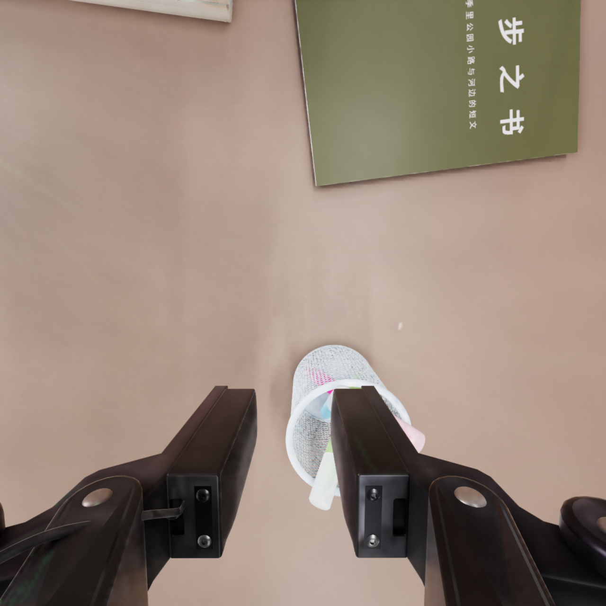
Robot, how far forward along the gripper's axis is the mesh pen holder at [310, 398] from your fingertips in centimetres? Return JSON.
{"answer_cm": 9.0}
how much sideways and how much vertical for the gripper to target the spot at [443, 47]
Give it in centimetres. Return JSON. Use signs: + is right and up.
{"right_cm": 12.4, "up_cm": 24.5}
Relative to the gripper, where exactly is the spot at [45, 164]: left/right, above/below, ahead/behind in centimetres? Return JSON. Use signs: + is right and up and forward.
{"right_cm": -23.4, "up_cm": 15.3, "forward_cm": 17.2}
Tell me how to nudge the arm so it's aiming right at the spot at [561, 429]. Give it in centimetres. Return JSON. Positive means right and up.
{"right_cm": 28.4, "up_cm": -11.5}
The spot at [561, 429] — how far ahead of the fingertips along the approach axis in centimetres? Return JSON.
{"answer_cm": 19.7}
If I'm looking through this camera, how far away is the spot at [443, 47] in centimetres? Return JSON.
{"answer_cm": 24.6}
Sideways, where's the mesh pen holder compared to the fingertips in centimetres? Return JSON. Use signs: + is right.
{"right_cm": 0.8}
